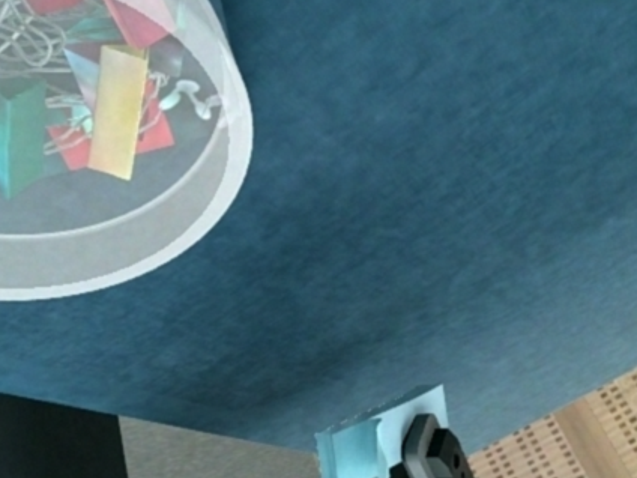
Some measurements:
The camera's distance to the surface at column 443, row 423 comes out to 9.7 inches.
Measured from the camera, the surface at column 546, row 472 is 42.5 inches away.
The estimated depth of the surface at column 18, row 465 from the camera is 19.3 inches.
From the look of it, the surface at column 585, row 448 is 41.9 inches from the camera.
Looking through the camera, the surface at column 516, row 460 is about 43.7 inches away.
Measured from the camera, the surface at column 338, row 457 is 7.5 inches away.
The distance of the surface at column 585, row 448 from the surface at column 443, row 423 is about 37.8 inches.
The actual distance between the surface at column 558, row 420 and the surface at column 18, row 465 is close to 35.8 inches.
